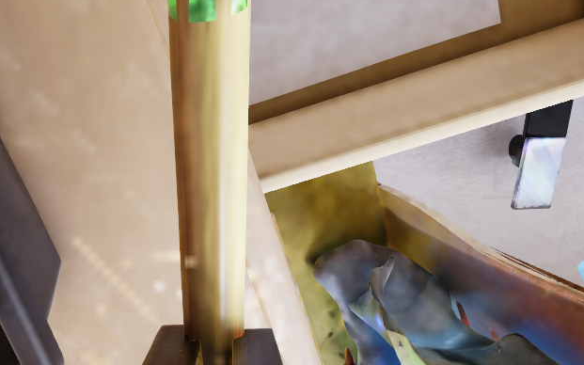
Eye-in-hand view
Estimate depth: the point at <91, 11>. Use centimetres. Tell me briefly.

Measured from the camera, the point at <91, 11> is 13.3cm away.

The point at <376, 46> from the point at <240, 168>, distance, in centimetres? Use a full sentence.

In the real scene, the point at <376, 46> and the point at <240, 168> are separated by 25.7cm, point to point.

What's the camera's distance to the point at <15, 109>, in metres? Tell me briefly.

The point at <15, 109> is at a depth of 0.139m.

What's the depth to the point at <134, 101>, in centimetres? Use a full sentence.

Seen from the camera, the point at <134, 101> lies at a depth of 14.3cm.

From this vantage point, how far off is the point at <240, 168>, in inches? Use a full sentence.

Relative to the camera, the point at <240, 168> sits at a depth of 2.4in.

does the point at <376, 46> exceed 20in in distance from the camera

no

